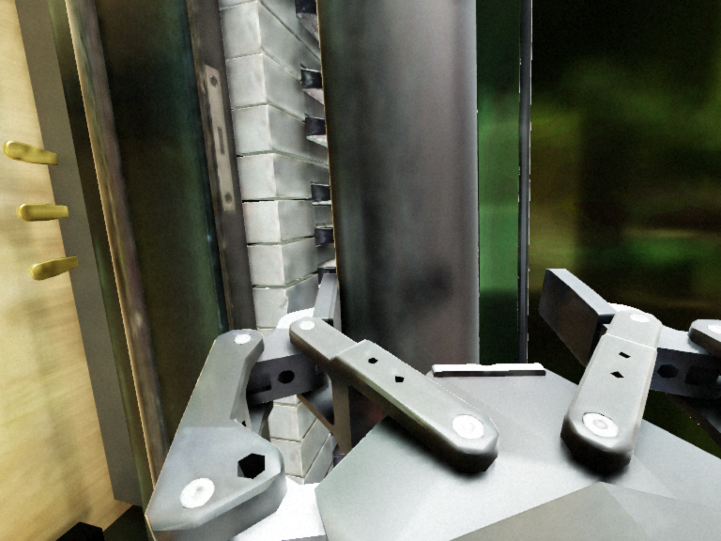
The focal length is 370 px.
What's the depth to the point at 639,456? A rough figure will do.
7 centimeters.
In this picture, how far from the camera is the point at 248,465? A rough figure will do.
7 centimeters.
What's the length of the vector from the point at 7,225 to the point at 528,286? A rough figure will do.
92 centimeters.
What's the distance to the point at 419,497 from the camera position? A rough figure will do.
6 centimeters.
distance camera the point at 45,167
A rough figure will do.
76 centimeters.
